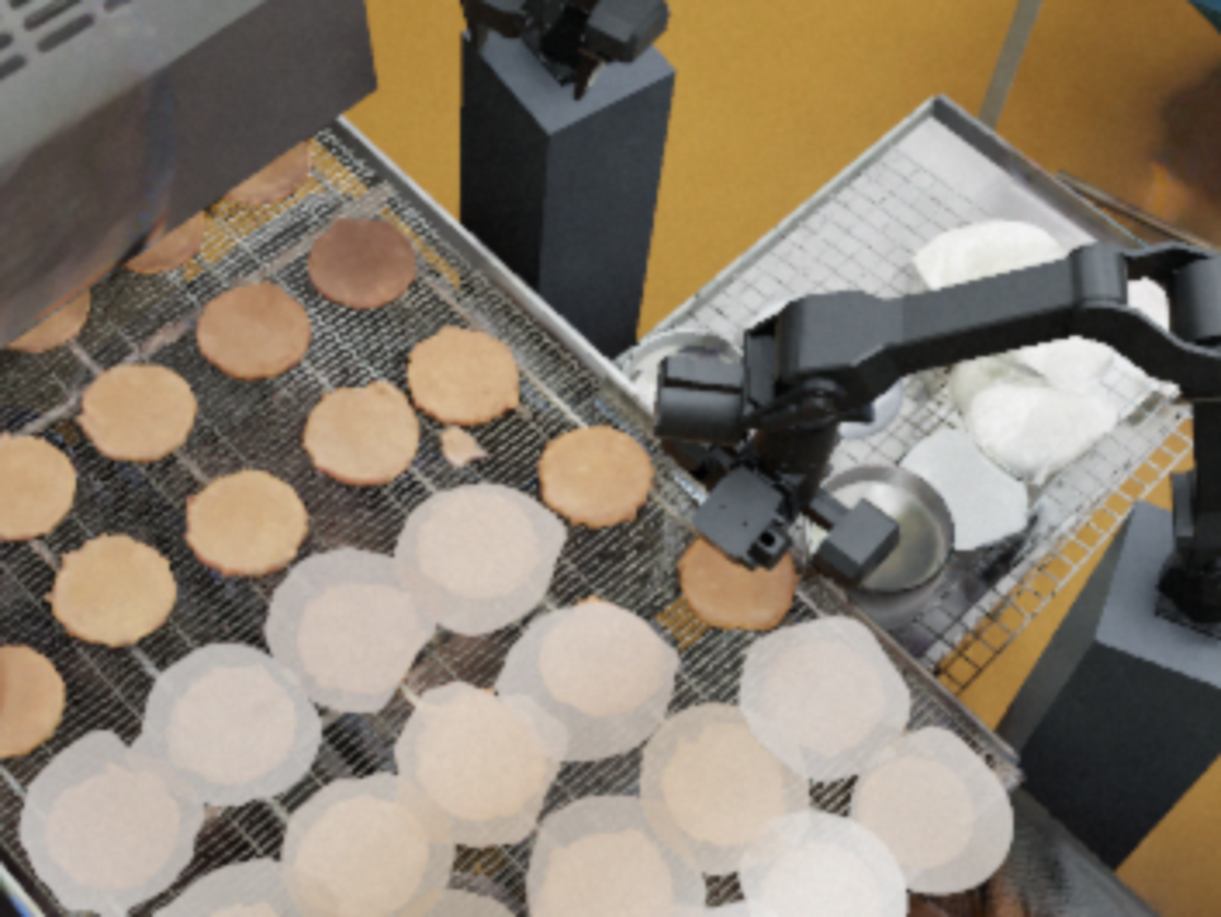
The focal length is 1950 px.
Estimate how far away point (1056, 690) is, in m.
1.638
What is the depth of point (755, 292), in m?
2.052
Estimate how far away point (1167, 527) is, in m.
1.581
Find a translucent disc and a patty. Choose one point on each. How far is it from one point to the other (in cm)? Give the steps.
Translucent disc: at (361, 852), depth: about 139.0 cm
Patty: at (236, 510), depth: about 151.1 cm
Difference in the image plane: about 27.4 cm
Depth difference = 151.1 - 139.0 = 12.1 cm
Total distance = sqrt(difference in the image plane^2 + depth difference^2) = sqrt(27.4^2 + 12.1^2) = 30.0 cm
